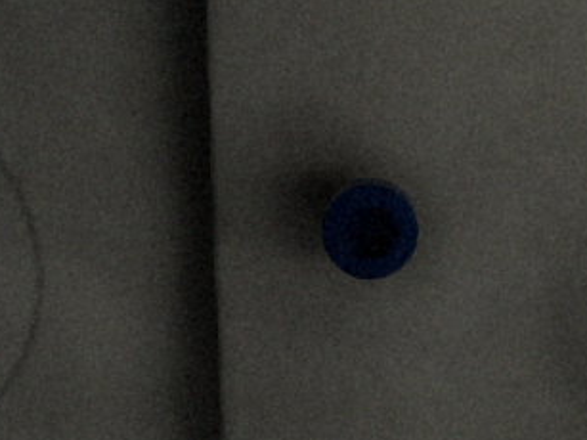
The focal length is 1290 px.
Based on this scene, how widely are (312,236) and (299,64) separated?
2.4 centimetres

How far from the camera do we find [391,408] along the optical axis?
19.0cm

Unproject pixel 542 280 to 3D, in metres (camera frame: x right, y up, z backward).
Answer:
(0.036, -0.009, -0.185)

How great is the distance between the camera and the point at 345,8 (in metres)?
0.18

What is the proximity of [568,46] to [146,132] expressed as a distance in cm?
6.5

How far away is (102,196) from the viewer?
0.662 feet

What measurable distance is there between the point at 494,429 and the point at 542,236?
0.098ft

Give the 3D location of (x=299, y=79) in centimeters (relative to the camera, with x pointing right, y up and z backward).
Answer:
(0.1, 2.0, -18.3)

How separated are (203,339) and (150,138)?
1.28 inches

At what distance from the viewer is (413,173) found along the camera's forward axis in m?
0.18

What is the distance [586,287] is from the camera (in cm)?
18.5

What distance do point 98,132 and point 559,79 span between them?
7.0cm

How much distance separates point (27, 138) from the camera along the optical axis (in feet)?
0.66

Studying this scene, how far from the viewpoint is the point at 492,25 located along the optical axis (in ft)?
0.59

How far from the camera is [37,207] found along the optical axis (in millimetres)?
203

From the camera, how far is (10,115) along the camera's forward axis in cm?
20.1

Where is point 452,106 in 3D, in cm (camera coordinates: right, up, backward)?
(2.2, 1.6, -18.2)
